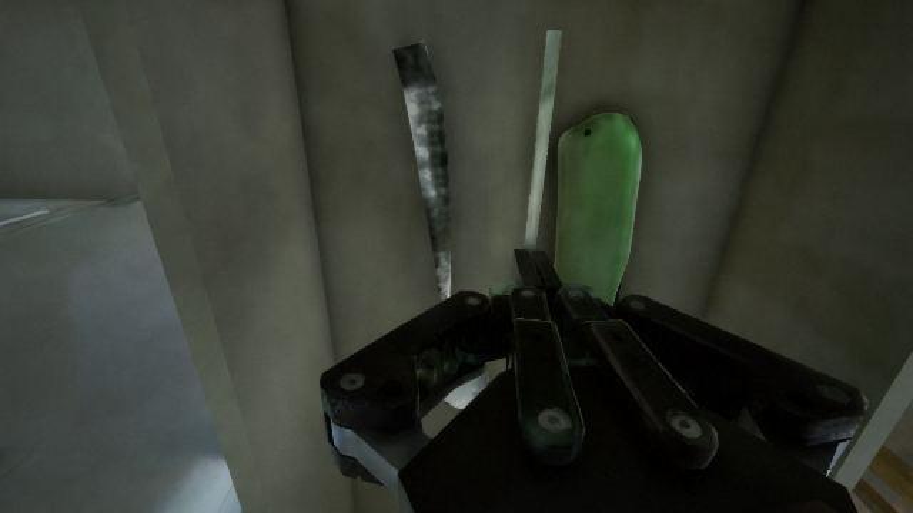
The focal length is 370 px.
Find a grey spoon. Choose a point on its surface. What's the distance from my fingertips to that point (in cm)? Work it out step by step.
Where the fingertips would meet: pixel (526, 271), depth ≈ 17.2 cm
Grey spoon: pixel (407, 63), depth ≈ 15.2 cm
Forward = object depth - fingertip depth = 15.2 - 17.2 = -2.0 cm
Right of the fingertips ≈ -5.2 cm
Down from the fingertips ≈ -8.5 cm
Distance = √(forward² + right² + down²) = √((-2.0)² + (-5.2)² + (-8.5)²) = 10.2 cm
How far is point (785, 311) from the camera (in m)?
0.178
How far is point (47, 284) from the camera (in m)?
0.441
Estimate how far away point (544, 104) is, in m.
0.141
